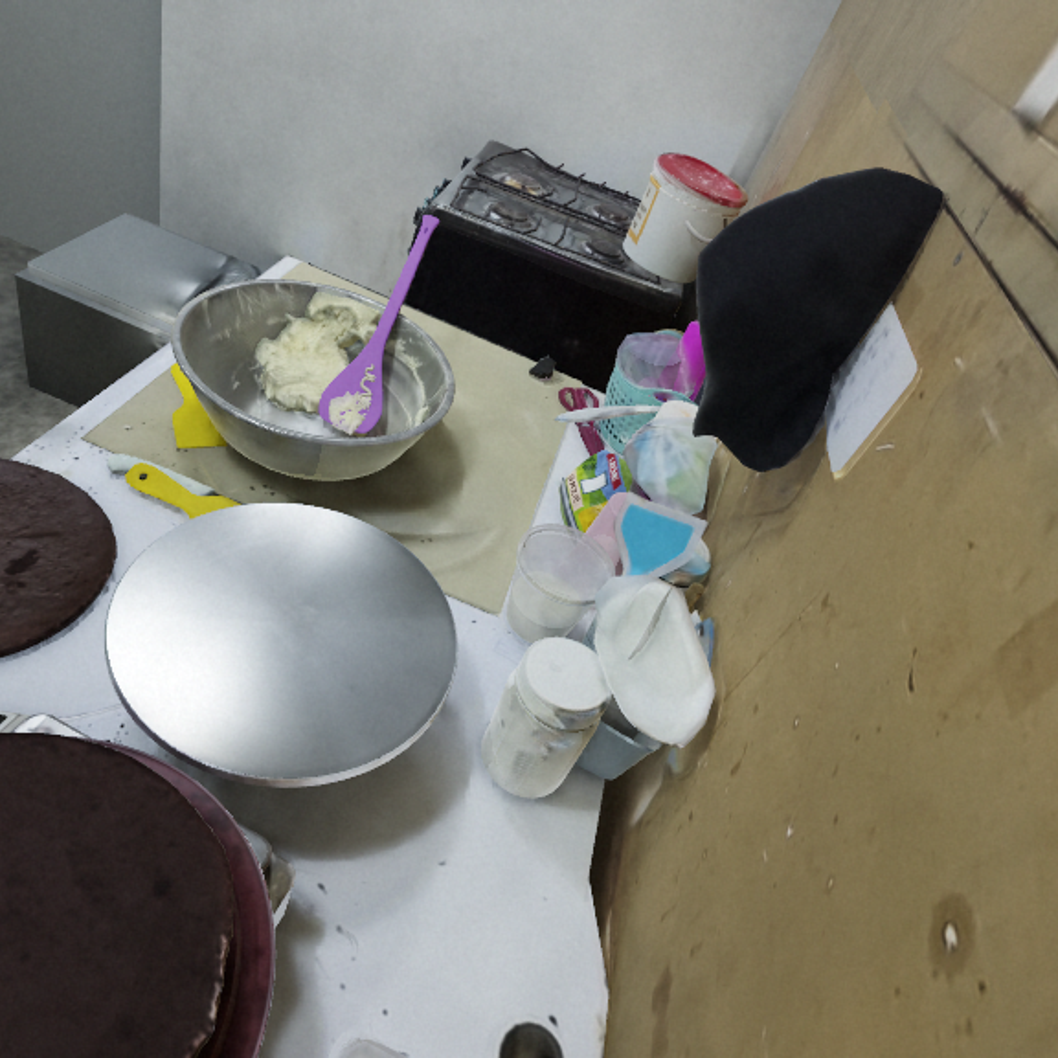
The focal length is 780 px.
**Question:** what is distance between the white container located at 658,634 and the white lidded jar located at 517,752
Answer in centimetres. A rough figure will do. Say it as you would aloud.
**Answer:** Seventeen centimetres.

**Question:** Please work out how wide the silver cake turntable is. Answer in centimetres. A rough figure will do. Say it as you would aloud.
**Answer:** Thirty centimetres.

